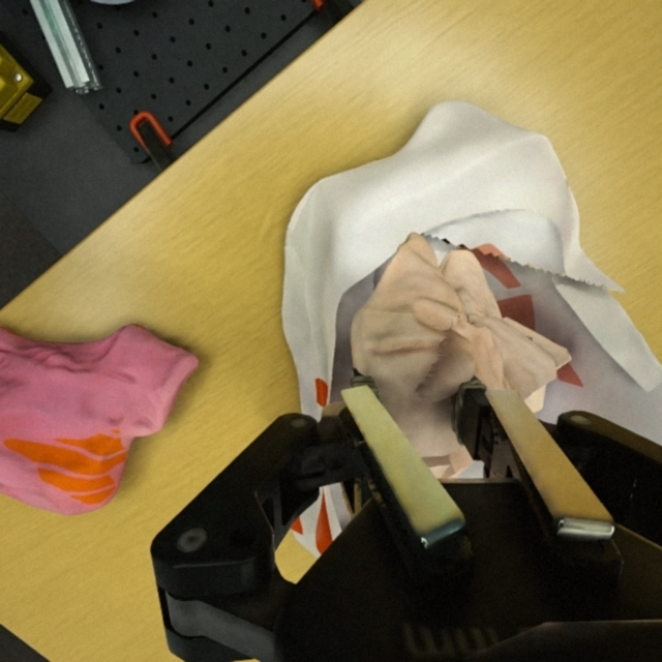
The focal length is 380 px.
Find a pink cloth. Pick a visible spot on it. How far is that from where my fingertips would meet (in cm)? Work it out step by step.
Where the fingertips would meet: pixel (406, 388), depth: about 17.0 cm
Pink cloth: pixel (50, 389), depth: about 30.6 cm
Ahead = object depth - fingertip depth = 30.6 - 17.0 = 13.6 cm
Right of the fingertips: about -25.8 cm
Down from the fingertips: about 2.1 cm
Straight-line distance = sqrt(ahead^2 + right^2 + down^2) = sqrt(13.6^2 + (-25.8)^2 + 2.1^2) = 29.2 cm
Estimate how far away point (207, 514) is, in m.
0.08
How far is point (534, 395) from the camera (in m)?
0.26
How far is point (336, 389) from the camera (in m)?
0.35
